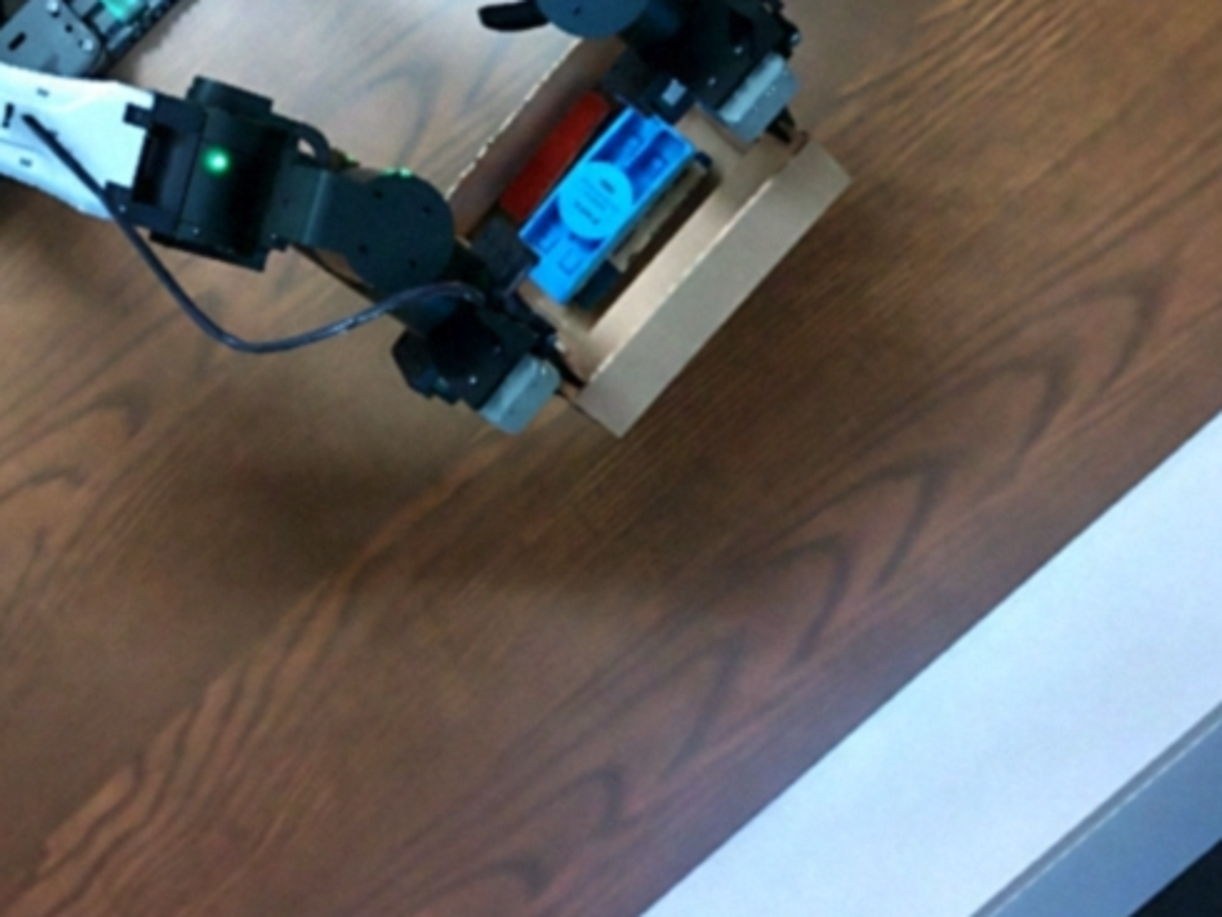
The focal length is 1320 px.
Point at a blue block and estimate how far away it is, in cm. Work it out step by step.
Position in the image: (573, 208)
Edge pixels: (569, 175), (631, 229)
Size in pixels = √((631 − 569)² + (229 − 175)²) = 82 px
True size ≈ 5.7 cm
Distance from the camera = focal length × true size ÷ size in pixels = 1320 × 5.7 ÷ 82 = 91.8 cm
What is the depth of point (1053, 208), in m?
0.942
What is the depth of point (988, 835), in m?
0.658
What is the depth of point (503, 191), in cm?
97.2
